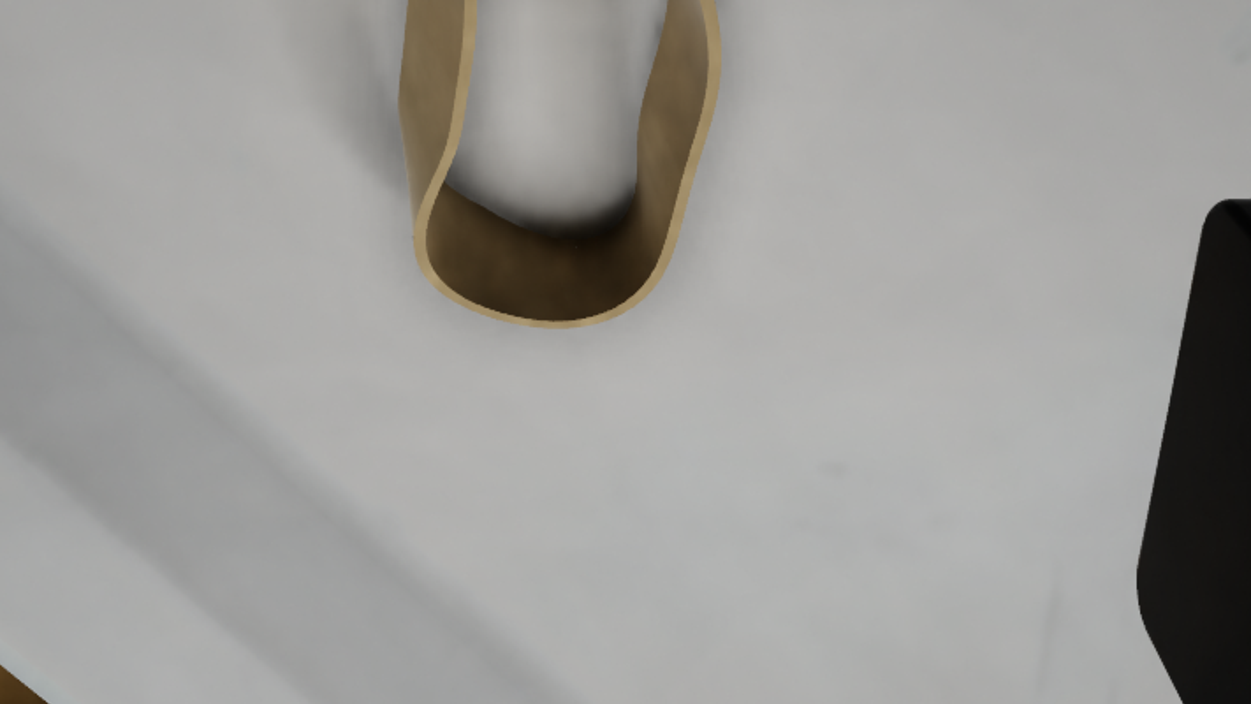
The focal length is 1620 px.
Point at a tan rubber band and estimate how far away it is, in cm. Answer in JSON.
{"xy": [461, 259], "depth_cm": 15.2}
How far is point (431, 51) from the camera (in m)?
0.137
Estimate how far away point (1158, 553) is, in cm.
7.2
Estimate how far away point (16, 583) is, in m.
0.171
